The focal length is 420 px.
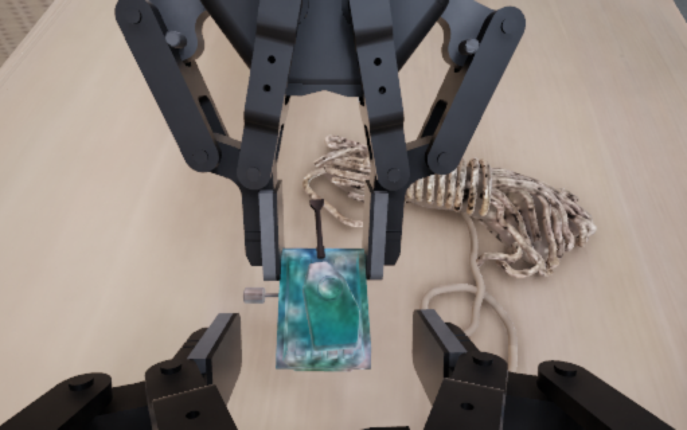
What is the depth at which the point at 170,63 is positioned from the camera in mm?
137

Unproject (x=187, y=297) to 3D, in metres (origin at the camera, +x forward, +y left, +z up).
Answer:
(0.274, 0.102, -0.054)

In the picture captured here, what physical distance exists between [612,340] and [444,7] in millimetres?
244

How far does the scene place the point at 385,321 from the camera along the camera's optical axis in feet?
0.888

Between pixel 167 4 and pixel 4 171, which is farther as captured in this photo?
pixel 4 171

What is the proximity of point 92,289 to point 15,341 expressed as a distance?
4.9cm

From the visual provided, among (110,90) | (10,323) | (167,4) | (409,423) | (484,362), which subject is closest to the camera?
(484,362)

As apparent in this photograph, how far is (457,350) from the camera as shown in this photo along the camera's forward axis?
4.54 inches

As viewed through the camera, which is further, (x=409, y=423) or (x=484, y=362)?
(x=409, y=423)

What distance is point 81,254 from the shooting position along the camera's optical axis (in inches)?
11.29

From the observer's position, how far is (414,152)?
0.155 meters

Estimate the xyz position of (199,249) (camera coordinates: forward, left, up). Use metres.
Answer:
(0.293, 0.101, -0.024)

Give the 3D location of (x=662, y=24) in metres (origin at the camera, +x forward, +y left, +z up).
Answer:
(0.466, -0.355, 0.212)

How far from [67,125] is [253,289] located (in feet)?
0.949

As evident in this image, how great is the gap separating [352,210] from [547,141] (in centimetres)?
18.6

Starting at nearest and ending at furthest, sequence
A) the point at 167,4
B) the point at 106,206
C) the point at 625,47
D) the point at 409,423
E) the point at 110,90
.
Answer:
the point at 167,4, the point at 409,423, the point at 106,206, the point at 110,90, the point at 625,47

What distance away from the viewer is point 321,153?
34.4 cm

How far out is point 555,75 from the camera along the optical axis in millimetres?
411

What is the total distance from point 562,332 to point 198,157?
25.0 cm

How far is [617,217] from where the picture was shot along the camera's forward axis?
1.060 feet

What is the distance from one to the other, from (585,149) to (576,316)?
157 millimetres

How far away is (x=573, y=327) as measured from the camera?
274 mm

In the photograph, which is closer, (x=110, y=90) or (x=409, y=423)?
(x=409, y=423)
